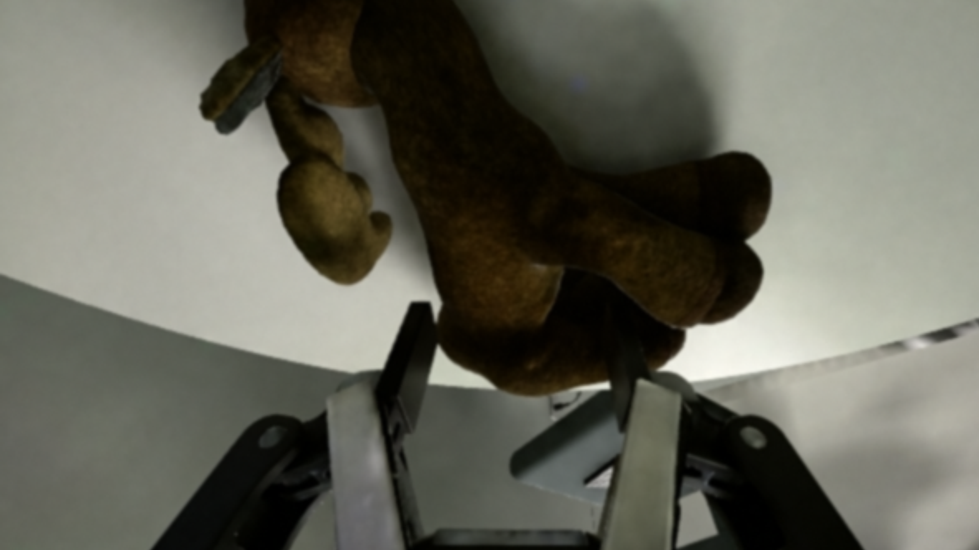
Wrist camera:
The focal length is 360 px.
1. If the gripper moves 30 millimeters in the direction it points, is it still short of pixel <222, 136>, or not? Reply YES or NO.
YES.
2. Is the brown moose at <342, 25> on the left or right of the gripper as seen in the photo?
Left.
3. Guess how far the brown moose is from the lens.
Approximately 87 millimeters.
